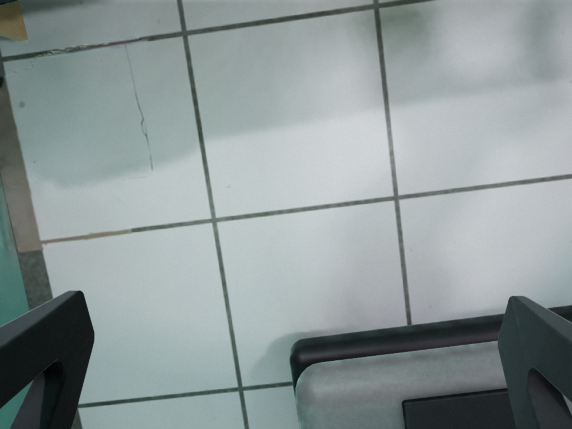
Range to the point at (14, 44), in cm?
80.8 cm

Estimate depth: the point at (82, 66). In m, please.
0.809 m

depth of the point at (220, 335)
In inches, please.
34.2 in

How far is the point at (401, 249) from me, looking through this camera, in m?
0.837 m

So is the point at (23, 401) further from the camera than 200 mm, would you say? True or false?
false

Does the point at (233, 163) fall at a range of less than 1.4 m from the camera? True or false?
true

